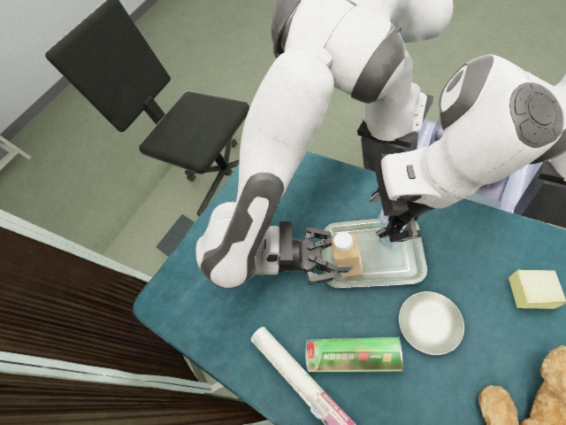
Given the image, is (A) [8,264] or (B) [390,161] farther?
(A) [8,264]

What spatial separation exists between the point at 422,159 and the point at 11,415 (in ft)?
2.103

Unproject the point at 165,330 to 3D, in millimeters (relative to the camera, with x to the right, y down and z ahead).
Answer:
(-308, 312, 869)

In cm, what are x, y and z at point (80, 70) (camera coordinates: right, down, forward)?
(-86.0, -60.4, 142.1)

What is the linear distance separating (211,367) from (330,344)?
30.6 centimetres

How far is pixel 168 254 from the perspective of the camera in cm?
176.6

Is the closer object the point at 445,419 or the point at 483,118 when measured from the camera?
the point at 483,118

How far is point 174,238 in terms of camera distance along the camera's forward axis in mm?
1809

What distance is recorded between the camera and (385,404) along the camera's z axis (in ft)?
2.123

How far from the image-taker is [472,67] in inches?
15.44

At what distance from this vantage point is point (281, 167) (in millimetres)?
496

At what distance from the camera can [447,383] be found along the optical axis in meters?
0.633

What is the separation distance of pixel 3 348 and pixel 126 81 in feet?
4.230

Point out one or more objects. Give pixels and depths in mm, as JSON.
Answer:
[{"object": "office chair", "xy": [103, 46], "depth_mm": 1469}, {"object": "round plate", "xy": [431, 316], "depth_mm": 700}, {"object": "brown teddy bear", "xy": [562, 366], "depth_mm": 498}, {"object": "green chips can", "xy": [330, 360], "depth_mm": 660}, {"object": "yellow cube", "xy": [538, 291], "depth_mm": 614}]

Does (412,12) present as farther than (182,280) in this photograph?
No

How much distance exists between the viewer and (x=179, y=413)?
2.371ft

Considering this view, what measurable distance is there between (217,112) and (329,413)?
1444 mm

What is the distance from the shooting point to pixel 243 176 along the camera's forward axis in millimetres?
503
